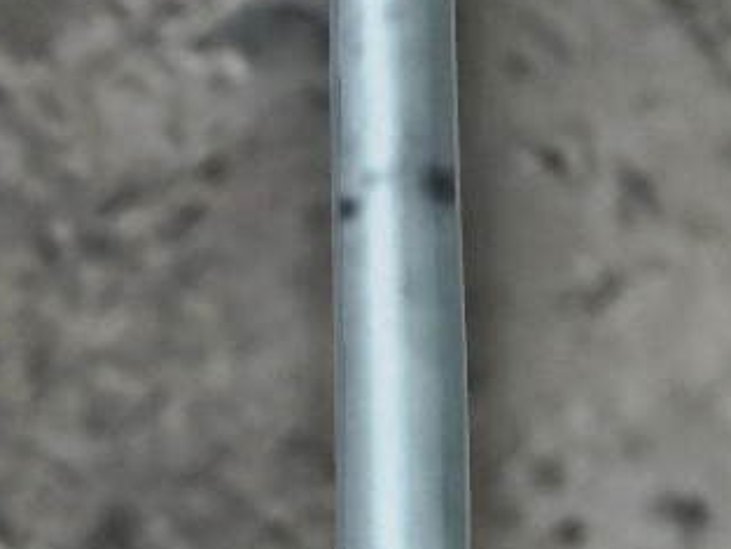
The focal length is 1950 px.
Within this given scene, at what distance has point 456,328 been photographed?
0.721 feet

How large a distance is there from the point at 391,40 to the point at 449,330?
0.034m

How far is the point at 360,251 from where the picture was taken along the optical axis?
8.69 inches

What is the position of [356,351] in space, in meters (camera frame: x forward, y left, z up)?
(0.218, 0.001, -0.009)

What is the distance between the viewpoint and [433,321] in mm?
218

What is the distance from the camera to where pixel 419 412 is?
0.214m

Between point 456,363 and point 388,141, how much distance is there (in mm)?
26

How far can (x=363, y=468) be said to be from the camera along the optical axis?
21.4 centimetres

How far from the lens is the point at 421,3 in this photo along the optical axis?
228 mm

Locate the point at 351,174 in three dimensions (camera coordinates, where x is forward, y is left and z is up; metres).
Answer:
(0.224, 0.002, 0.011)

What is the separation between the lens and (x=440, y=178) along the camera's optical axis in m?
0.223

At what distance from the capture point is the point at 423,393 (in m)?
0.215

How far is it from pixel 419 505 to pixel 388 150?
0.134 ft

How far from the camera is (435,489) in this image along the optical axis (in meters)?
0.212

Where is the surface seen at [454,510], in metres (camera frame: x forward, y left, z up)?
(0.213, -0.010, -0.026)
